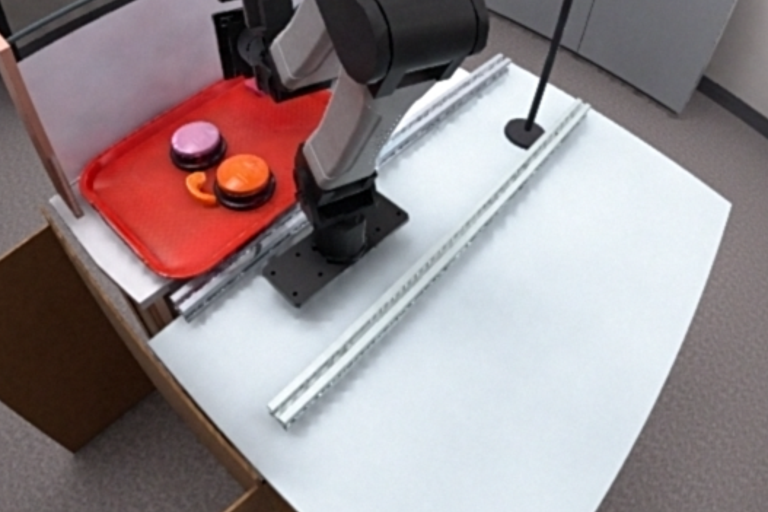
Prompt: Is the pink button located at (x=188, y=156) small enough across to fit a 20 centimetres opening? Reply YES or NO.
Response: YES.

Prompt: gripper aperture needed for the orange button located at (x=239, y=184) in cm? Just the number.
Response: 8.5

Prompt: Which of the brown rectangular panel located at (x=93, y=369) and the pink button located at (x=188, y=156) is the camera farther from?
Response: brown rectangular panel

